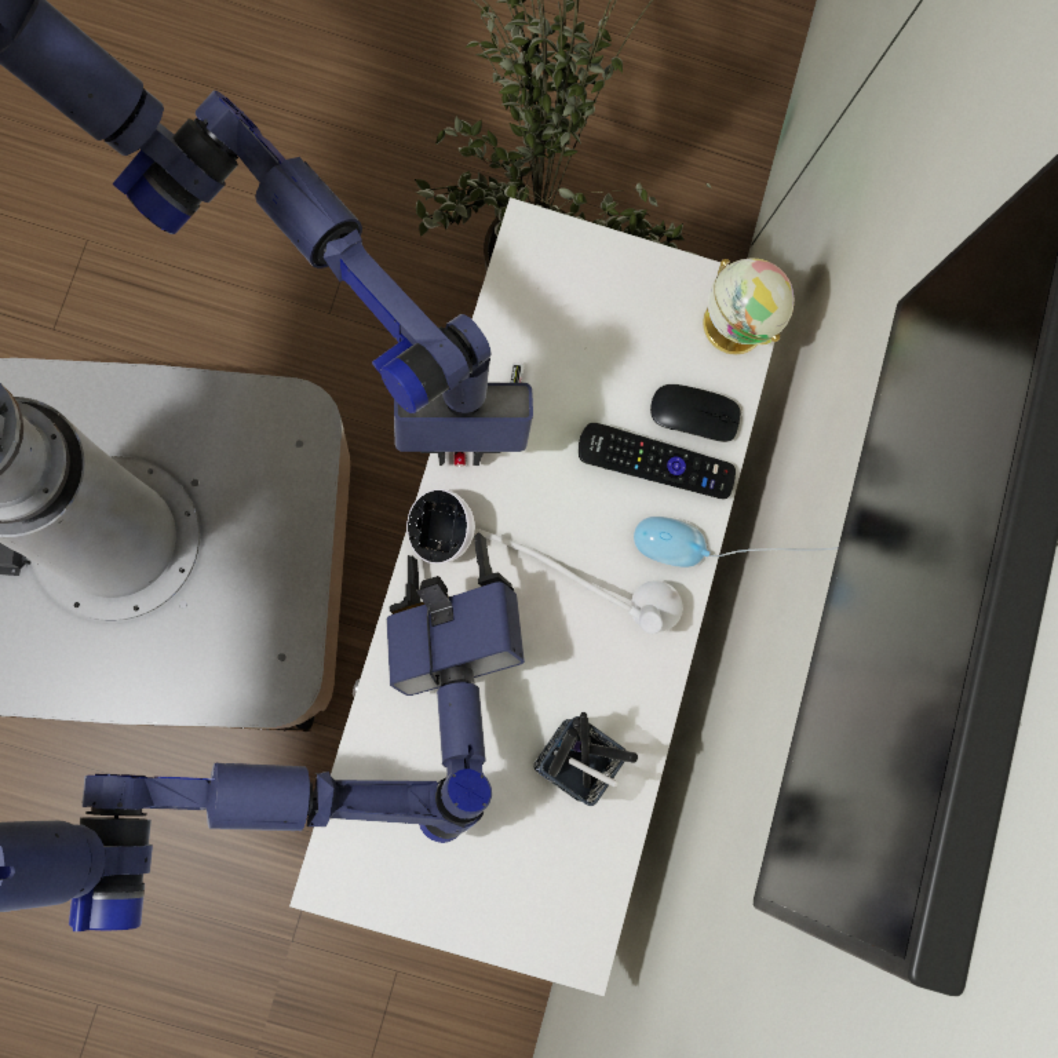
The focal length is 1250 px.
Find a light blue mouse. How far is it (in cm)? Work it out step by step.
Pixel: (664, 543)
Endpoints: (634, 532), (709, 551)
Apparent size = √((709 − 634)² + (551 − 532)²) = 77 px
Real size ≈ 9.4 cm
Depth = focal length × real size ÷ apparent size = 1250 × 9.4 ÷ 77 = 152.6 cm
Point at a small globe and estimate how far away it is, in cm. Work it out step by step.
Pixel: (730, 321)
Endpoints: (708, 297), (790, 317)
Apparent size = √((790 − 708)² + (317 − 297)²) = 84 px
Real size ≈ 9.9 cm
Depth = focal length × real size ÷ apparent size = 1250 × 9.9 ÷ 84 = 147.3 cm
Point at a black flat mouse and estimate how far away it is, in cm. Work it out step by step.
Pixel: (711, 420)
Endpoints: (651, 400), (739, 422)
Apparent size = √((739 − 651)² + (422 − 400)²) = 91 px
Real size ≈ 11.2 cm
Depth = focal length × real size ÷ apparent size = 1250 × 11.2 ÷ 91 = 153.8 cm
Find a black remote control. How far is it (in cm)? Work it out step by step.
Pixel: (610, 451)
Endpoints: (578, 439), (734, 482)
Apparent size = √((734 − 578)² + (482 − 439)²) = 162 px
Real size ≈ 19.9 cm
Depth = focal length × real size ÷ apparent size = 1250 × 19.9 ÷ 162 = 153.5 cm
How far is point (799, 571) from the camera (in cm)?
133.9
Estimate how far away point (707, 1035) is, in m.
1.17
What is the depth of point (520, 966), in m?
1.42
